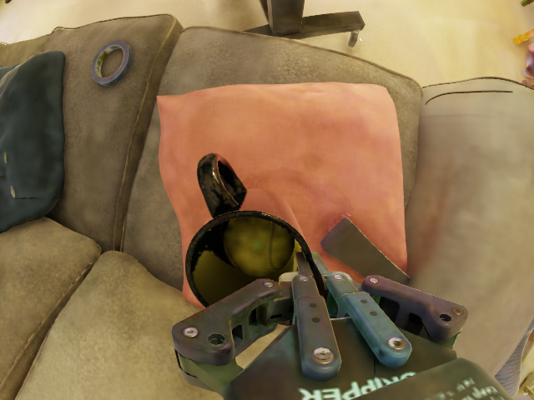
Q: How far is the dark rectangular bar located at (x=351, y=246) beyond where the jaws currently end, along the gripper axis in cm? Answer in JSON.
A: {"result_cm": 13.9}
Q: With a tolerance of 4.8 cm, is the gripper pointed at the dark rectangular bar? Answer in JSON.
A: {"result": false}
